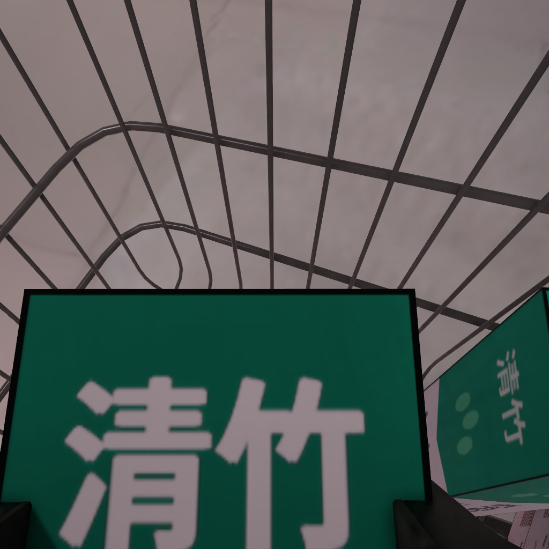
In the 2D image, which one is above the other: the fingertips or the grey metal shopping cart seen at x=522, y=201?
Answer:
The grey metal shopping cart seen at x=522, y=201.
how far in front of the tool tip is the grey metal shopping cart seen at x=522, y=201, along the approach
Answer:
12.9 cm.
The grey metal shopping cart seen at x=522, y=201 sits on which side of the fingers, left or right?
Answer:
Right.
